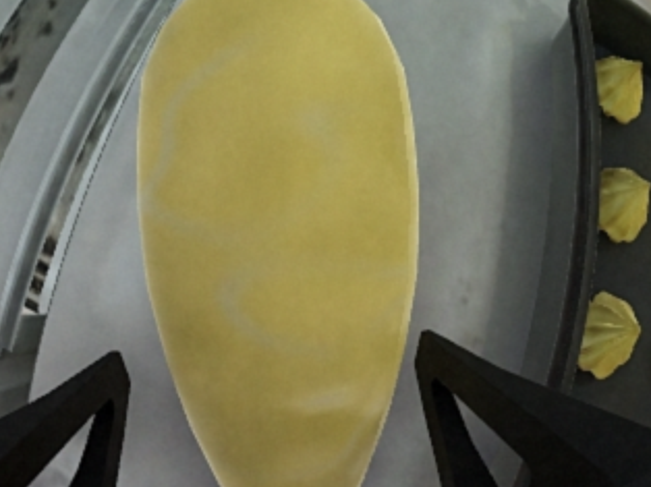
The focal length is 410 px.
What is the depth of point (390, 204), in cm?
8.1
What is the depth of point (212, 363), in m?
0.083
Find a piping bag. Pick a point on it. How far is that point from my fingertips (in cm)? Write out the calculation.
Where the fingertips would meet: at (269, 360), depth: about 11.7 cm
Piping bag: at (305, 104), depth: about 7.2 cm
Ahead = object depth - fingertip depth = 7.2 - 11.7 = -4.5 cm
Right of the fingertips: about 0.8 cm
Down from the fingertips: about -5.9 cm
Distance = sqrt(ahead^2 + right^2 + down^2) = sqrt((-4.5)^2 + 0.8^2 + (-5.9)^2) = 7.5 cm
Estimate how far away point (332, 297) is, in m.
0.077
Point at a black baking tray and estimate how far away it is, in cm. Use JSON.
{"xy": [562, 212], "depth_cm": 13.4}
